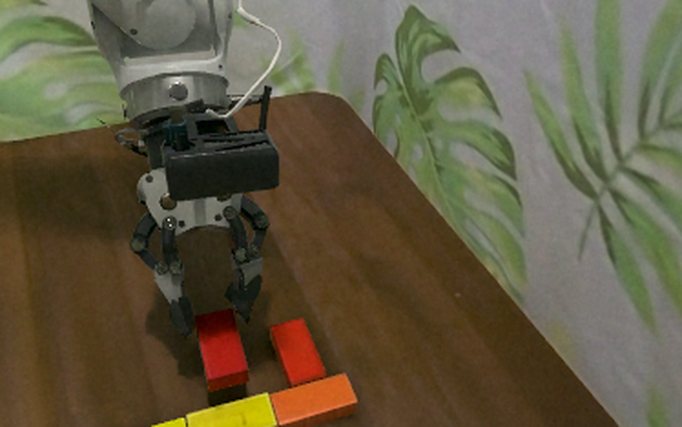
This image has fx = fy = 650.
### Could you tell me how far apart the spot at pixel [130, 28] and the red block at [225, 347] really are in metres? Round it. Just the number.
0.24

### please estimate depth for the red block at [225, 347]
(in metres) Round it. Just the number.
0.48

### How far away does the orange block at [330, 393] sit from the point where this was shot in metres? Round it. Just the number.
0.49

### How far does the camera sit from the spot at pixel [62, 345] in metres? Round it. Just the number.
0.53

### What's the range from the camera to the spot at pixel [130, 28] in metres? Round it. Just the number.
0.47

### Given the spot at pixel [42, 411] and the spot at pixel [318, 114], return the one farther from the camera.
spot at pixel [318, 114]

### checking depth order, the spot at pixel [407, 221] or the long yellow block at [261, 422] nearer the camera?
long yellow block at [261, 422]

